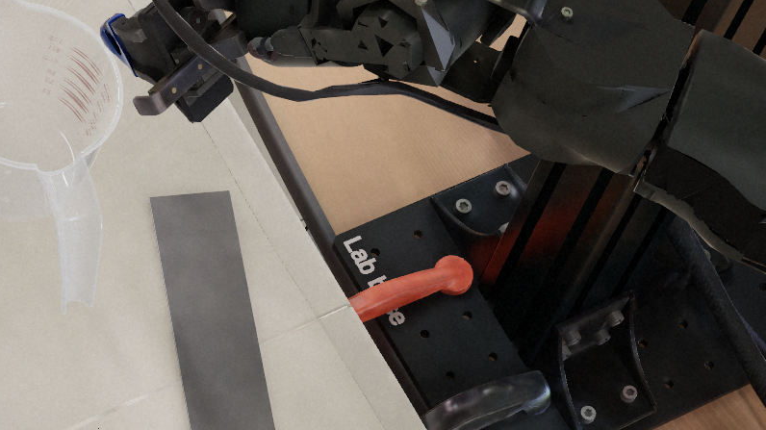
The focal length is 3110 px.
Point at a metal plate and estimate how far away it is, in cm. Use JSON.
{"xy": [200, 328], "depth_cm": 161.1}
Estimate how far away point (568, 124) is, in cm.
136.7
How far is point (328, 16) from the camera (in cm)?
140.9
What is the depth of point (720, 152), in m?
1.356
